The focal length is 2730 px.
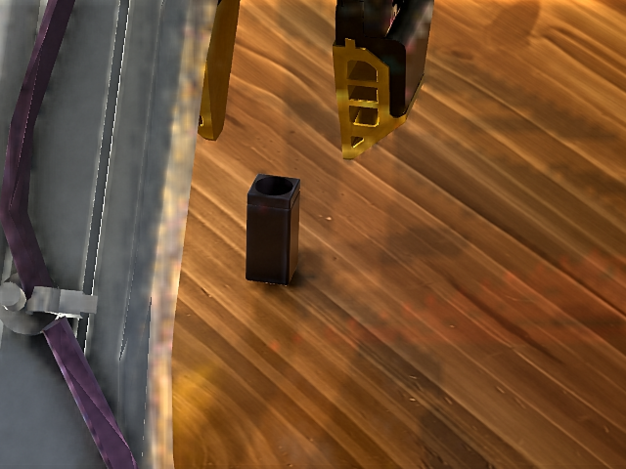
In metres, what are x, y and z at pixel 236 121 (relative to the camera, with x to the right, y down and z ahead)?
(-0.033, -0.048, 1.163)

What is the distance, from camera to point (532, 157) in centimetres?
114.1

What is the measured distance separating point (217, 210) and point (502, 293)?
4.96 inches

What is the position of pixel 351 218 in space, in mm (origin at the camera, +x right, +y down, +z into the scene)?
(15, -6, 1091)

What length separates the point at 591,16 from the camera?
4.156ft

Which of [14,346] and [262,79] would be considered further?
[262,79]

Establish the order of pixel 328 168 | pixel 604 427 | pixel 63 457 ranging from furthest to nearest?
1. pixel 328 168
2. pixel 604 427
3. pixel 63 457

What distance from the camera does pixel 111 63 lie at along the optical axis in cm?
63.3

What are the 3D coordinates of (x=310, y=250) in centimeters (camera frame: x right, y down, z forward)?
(-0.1, 0.6, 106.8)

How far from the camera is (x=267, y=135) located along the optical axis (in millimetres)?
1152

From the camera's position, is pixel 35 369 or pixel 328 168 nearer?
pixel 35 369

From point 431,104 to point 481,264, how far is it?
0.457 feet

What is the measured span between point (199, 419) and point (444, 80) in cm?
29.4

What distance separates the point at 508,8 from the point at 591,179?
169mm

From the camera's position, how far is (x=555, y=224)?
1092mm

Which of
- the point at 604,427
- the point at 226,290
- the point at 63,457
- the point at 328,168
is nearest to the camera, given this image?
the point at 63,457

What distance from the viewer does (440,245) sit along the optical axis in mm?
1074

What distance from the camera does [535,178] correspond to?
1125 mm

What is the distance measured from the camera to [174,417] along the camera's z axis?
37.84 inches

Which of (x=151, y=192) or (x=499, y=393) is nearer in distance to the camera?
(x=151, y=192)

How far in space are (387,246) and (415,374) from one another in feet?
0.309

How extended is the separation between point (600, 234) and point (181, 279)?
0.558ft

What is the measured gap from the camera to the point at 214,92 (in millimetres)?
1014
